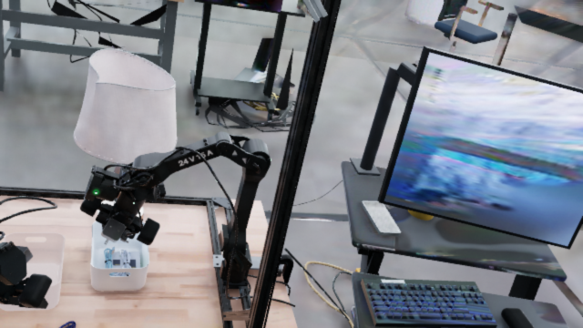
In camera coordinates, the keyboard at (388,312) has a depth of 147 cm.
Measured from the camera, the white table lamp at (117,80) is 161 cm away.
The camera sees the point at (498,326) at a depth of 154 cm.
